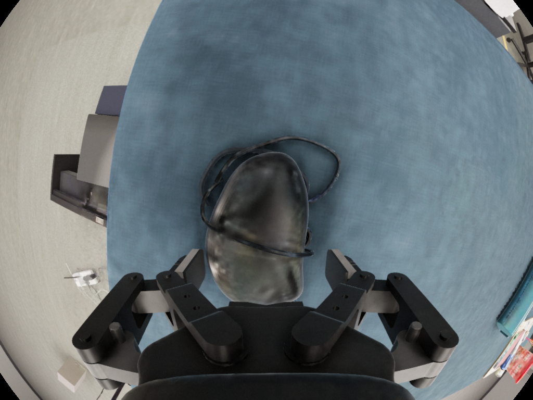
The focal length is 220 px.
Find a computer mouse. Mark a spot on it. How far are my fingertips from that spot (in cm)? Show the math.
Where the fingertips would meet: pixel (265, 259), depth ≈ 15.1 cm
Computer mouse: pixel (254, 214), depth ≈ 12.3 cm
Forward = object depth − fingertip depth = 12.3 − 15.1 = -2.8 cm
Right of the fingertips ≈ -0.6 cm
Down from the fingertips ≈ -3.4 cm
Straight-line distance = √(forward² + right² + down²) = √((-2.8)² + (-0.6)² + (-3.4)²) = 4.4 cm
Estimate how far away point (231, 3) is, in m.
0.130
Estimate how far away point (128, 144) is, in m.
0.148
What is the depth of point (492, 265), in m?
0.180
